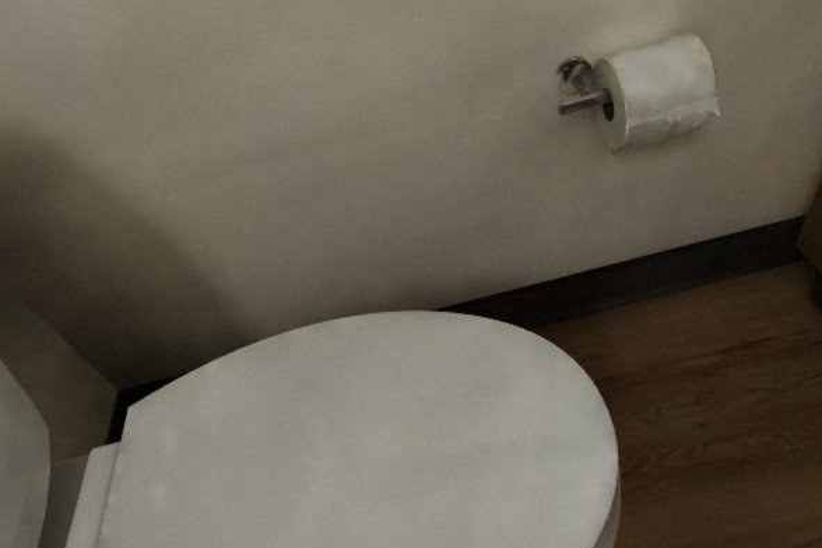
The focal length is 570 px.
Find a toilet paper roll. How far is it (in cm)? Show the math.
Pixel: (680, 67)
Opposite edges: (643, 44), (666, 138)
Size in the image = √((666 - 643)² + (138 - 44)²) = 97 px
Real size ≈ 11.6 cm
Depth = focal length × real size / size in the image = 570 × 11.6 / 97 = 68.2 cm
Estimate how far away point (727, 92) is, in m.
0.814
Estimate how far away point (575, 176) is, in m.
0.883
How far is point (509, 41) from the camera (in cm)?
71.6
